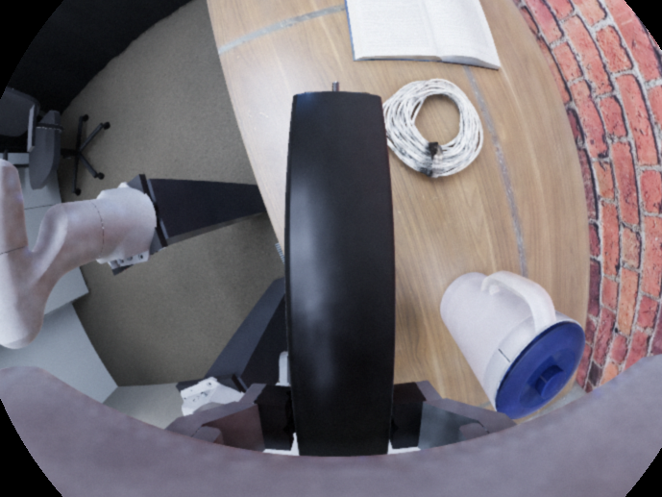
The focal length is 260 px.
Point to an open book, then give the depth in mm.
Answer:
[396,12], 345 mm

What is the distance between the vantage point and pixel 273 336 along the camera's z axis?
2.678 ft

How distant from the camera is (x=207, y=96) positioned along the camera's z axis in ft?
3.93

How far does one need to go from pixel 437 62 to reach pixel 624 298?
0.72 meters

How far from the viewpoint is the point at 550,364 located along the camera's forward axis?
212 mm

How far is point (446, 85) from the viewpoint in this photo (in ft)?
1.17

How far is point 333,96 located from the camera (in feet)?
0.24

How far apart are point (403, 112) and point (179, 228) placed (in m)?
0.52

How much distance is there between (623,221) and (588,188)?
131mm

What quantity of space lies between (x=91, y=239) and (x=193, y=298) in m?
1.30

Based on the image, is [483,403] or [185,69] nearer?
[483,403]

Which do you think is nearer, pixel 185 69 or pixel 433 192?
pixel 433 192

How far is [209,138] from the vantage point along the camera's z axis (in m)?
1.25

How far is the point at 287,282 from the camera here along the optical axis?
0.213 feet

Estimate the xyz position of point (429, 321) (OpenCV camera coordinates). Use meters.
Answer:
(0.203, 0.151, 0.491)

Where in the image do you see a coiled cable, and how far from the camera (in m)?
[409,93], 0.352 m

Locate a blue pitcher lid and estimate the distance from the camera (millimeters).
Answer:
(548, 350), 203 millimeters

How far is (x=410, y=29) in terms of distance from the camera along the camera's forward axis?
1.154 feet

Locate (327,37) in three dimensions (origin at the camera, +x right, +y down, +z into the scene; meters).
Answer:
(-0.013, -0.407, 0.382)

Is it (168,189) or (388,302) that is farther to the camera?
(168,189)
